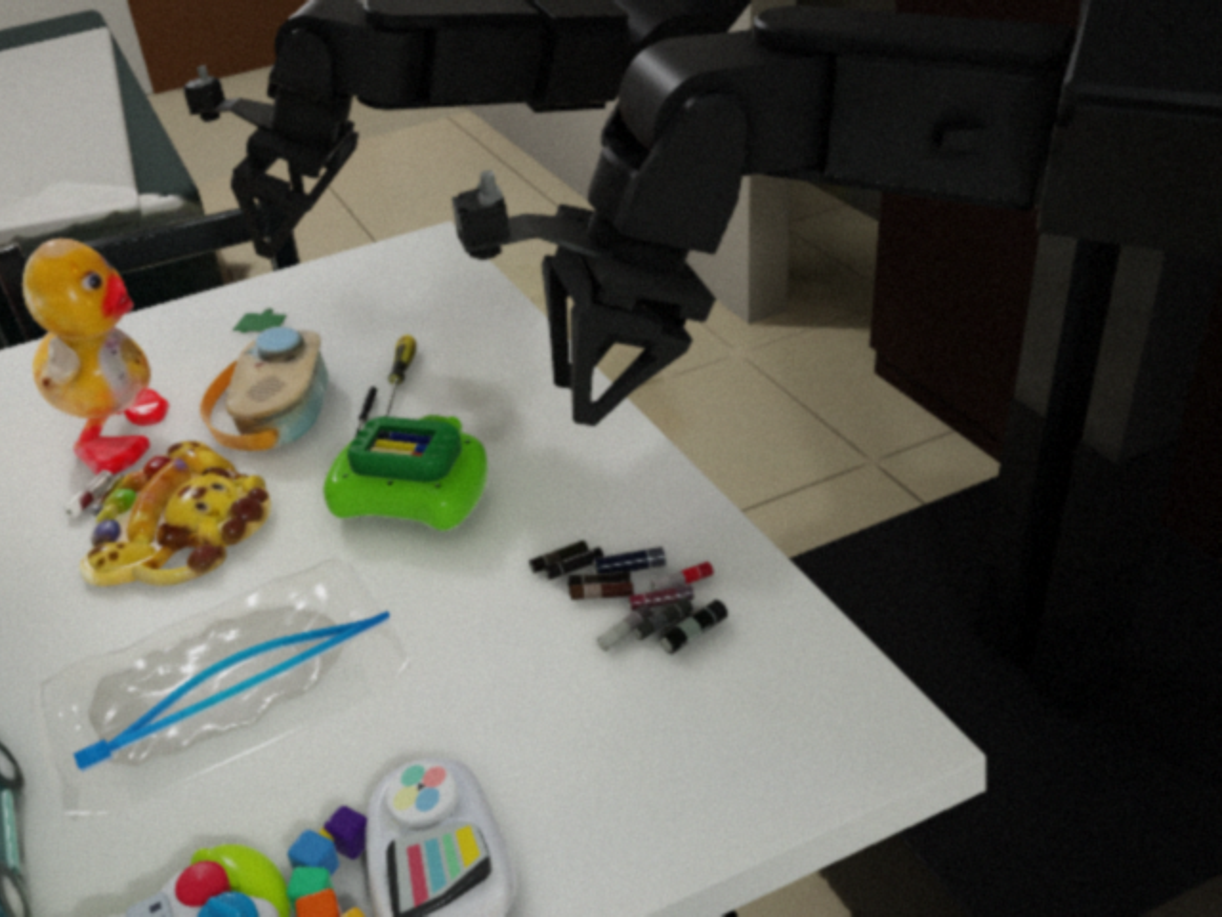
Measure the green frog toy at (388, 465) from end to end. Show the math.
Physical size ≈ 12.1 cm
Endpoints: (334, 459), (486, 478)
Apparent size = √((486 - 334)² + (478 - 459)²) = 153 px
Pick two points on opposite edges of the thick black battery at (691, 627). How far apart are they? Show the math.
Physical size ≈ 5.1 cm
Endpoints: (662, 647), (725, 605)
Apparent size = √((725 - 662)² + (647 - 605)²) = 76 px
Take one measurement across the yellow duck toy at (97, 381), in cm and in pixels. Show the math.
Physical size ≈ 19.5 cm
Endpoints: (47, 241), (128, 467)
Apparent size = √((128 - 47)² + (467 - 241)²) = 240 px
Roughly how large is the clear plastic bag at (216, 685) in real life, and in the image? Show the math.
Physical size ≈ 23.0 cm
Endpoints: (44, 759), (389, 612)
Apparent size = √((389 - 44)² + (759 - 612)²) = 375 px
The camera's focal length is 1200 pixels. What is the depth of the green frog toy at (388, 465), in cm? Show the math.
Depth = focal length · physical size / apparent size = 1200 · 12.1 / 153 = 94.9 cm
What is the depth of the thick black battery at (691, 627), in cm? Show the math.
Depth = focal length · physical size / apparent size = 1200 · 5.1 / 76 = 80.5 cm
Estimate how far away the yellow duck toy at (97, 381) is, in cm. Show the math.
Depth = focal length · physical size / apparent size = 1200 · 19.5 / 240 = 97.5 cm
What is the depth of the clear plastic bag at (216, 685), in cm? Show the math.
Depth = focal length · physical size / apparent size = 1200 · 23.0 / 375 = 73.6 cm
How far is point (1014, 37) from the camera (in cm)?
55.8
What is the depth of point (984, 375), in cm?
206.9
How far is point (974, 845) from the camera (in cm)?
124.7
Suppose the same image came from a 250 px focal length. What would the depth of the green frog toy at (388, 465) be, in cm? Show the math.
Depth = focal length · physical size / apparent size = 250 · 12.1 / 153 = 19.8 cm
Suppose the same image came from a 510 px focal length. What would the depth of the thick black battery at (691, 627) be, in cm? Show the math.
Depth = focal length · physical size / apparent size = 510 · 5.1 / 76 = 34.2 cm
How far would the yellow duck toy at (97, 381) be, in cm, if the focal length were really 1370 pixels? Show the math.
Depth = focal length · physical size / apparent size = 1370 · 19.5 / 240 = 111.3 cm
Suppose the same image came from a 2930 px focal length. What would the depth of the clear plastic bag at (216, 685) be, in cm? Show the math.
Depth = focal length · physical size / apparent size = 2930 · 23.0 / 375 = 179.7 cm
